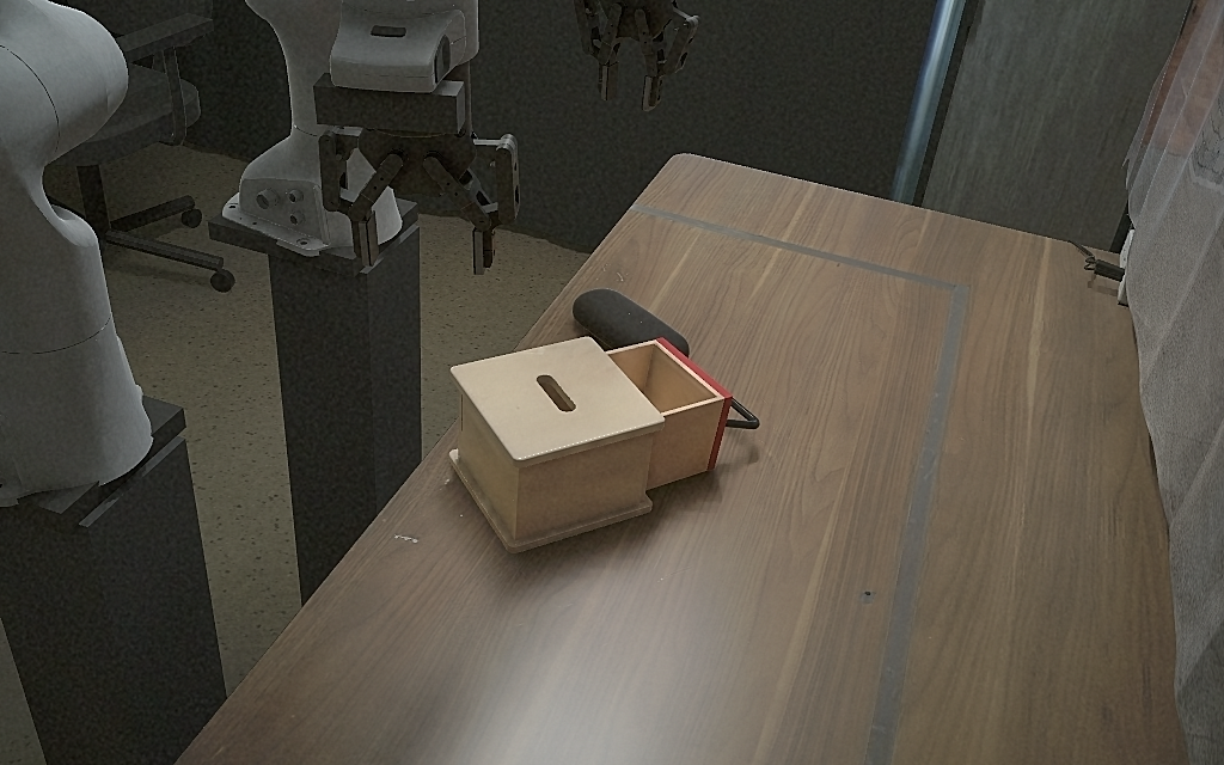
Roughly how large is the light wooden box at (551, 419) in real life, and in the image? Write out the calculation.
Real span ≈ 18.3 cm
Edges: (535, 347), (578, 534)
Span in the image = √((578 - 535)² + (534 - 347)²) = 192 px
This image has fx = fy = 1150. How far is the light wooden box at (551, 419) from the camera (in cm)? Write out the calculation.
Distance from the camera = focal length · real span / span in the image = 1150 · 18.3 / 192 = 109.6 cm
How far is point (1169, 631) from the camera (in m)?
1.030
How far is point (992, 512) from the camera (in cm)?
114.4
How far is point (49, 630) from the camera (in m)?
1.135
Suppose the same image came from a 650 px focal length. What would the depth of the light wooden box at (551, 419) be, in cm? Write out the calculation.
Distance from the camera = focal length · real span / span in the image = 650 · 18.3 / 192 = 62.0 cm
